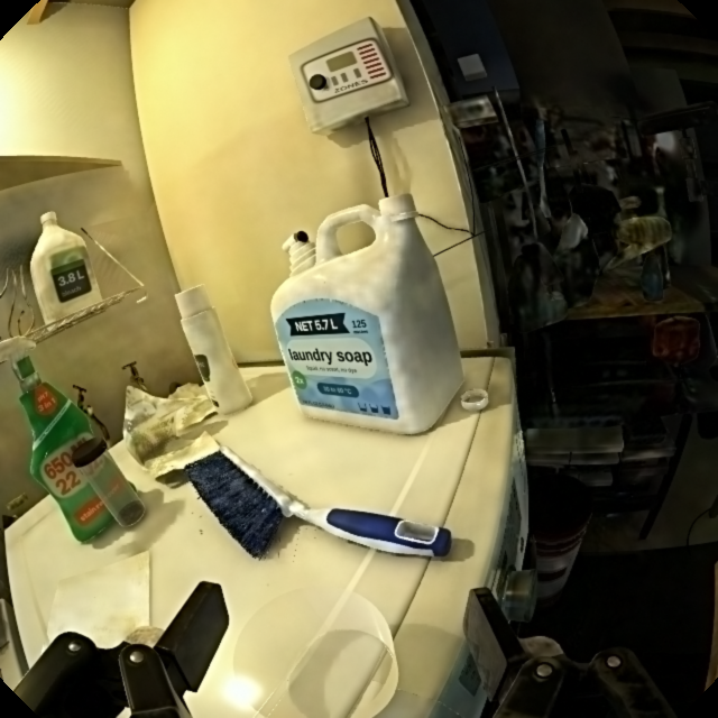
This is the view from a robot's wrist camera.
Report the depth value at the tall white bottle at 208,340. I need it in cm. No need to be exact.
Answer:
51 cm
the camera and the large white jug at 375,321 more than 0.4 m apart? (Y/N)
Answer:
N
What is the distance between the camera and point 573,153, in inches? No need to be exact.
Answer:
24 in
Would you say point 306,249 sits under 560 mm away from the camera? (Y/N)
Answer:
Y
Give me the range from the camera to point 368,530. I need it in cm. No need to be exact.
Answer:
22 cm
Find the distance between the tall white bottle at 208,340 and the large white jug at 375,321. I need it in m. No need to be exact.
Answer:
0.33 m
